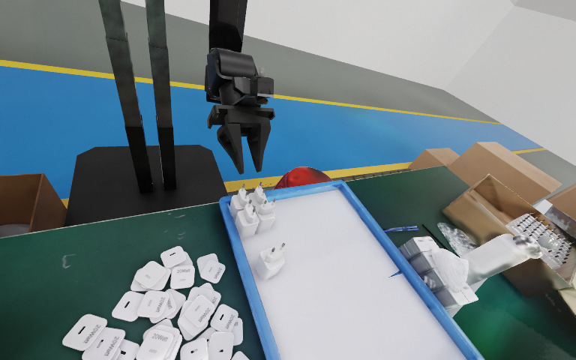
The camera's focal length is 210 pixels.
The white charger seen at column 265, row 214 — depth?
15 inches
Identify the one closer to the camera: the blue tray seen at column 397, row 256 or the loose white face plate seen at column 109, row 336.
the loose white face plate
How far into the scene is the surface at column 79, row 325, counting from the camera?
10 inches
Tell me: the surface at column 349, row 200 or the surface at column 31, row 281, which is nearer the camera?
the surface at column 31, row 281
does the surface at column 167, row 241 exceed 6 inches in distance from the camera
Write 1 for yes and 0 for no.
1
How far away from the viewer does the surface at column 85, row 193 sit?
34 inches
